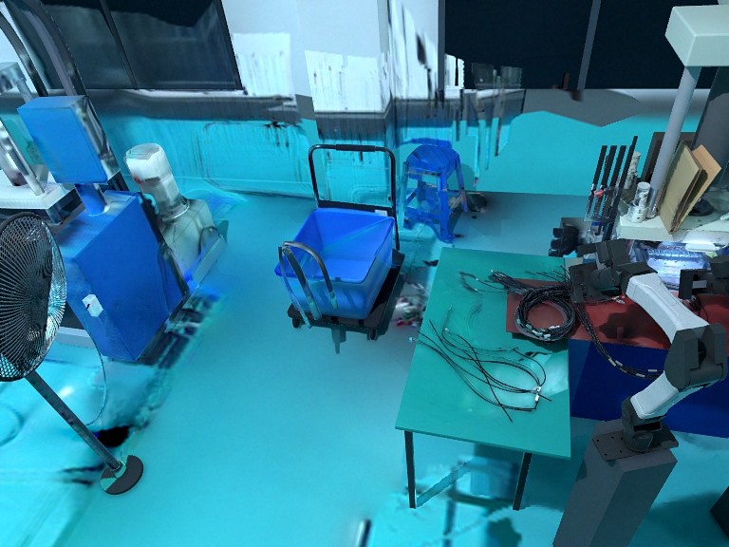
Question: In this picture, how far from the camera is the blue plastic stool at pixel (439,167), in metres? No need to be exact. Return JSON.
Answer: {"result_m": 3.1}

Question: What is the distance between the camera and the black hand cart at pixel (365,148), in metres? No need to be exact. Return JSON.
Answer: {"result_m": 2.7}

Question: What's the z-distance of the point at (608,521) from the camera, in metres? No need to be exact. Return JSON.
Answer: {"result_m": 1.4}

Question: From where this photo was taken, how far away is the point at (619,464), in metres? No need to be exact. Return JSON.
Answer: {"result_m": 1.3}

